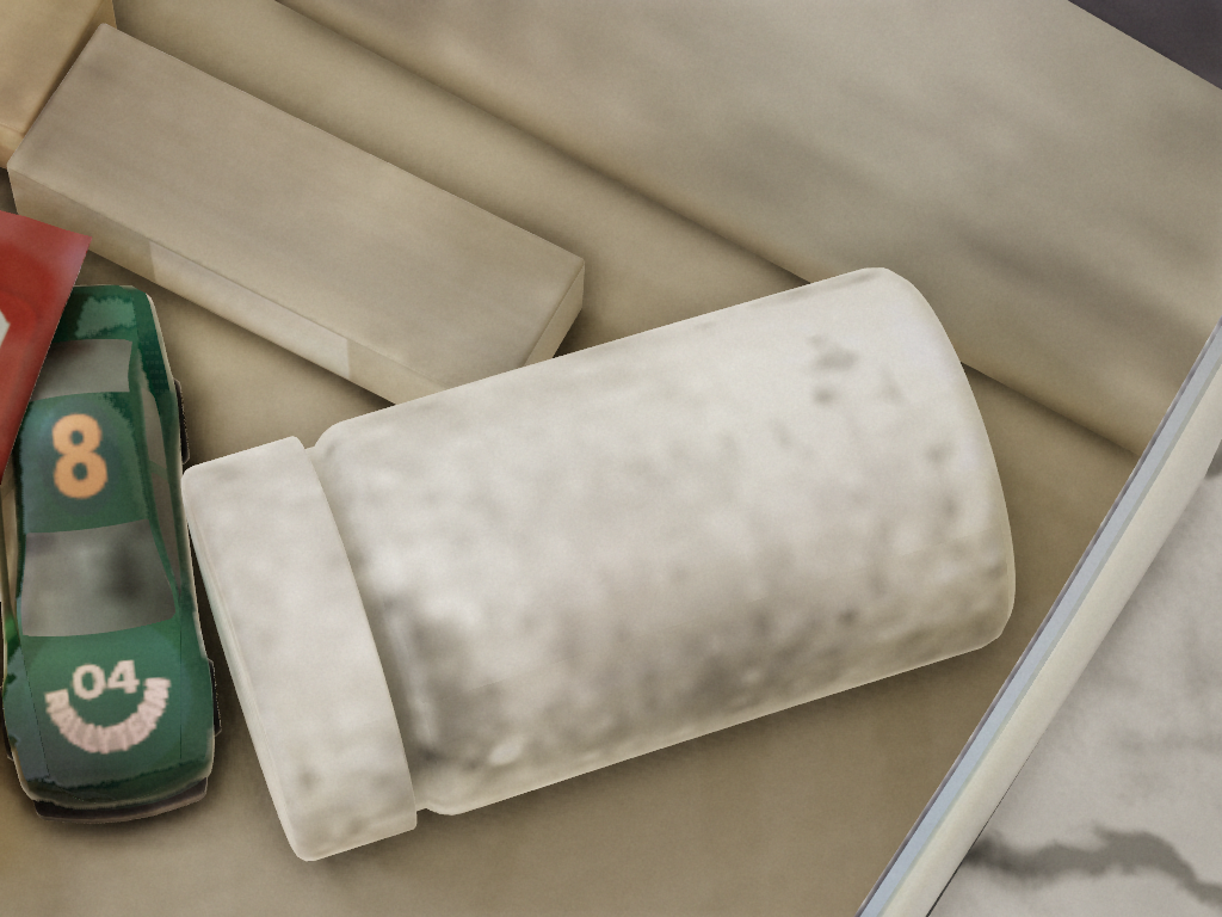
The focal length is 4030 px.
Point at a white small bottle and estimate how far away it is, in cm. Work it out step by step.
Position in the image: (715, 545)
Edge pixels: (615, 340), (733, 725)
Size in pixels = √((733 − 615)² + (725 − 340)²) = 403 px
Actual size ≈ 5.0 cm
Depth = focal length × actual size ÷ size in pixels = 4030 × 5.0 ÷ 403 = 50.0 cm
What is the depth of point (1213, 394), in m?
0.45
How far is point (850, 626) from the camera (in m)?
0.49
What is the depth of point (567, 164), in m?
0.56
